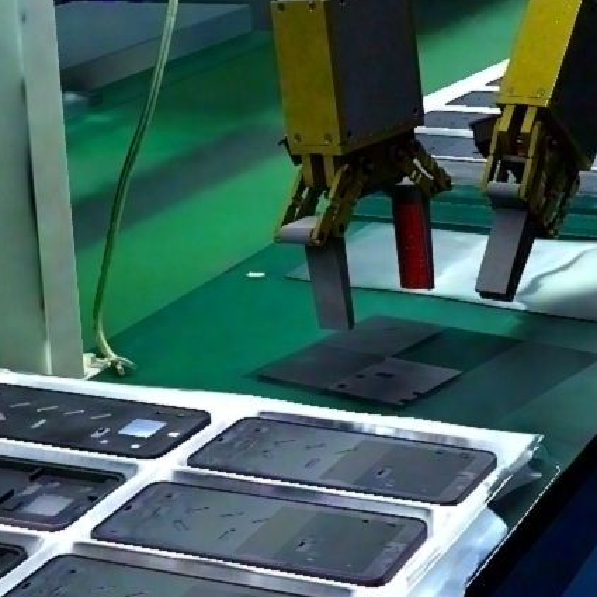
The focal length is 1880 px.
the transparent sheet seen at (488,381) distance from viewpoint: 1209 millimetres
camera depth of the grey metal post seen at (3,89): 1168 millimetres
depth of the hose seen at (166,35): 1285 millimetres
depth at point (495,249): 1261 millimetres
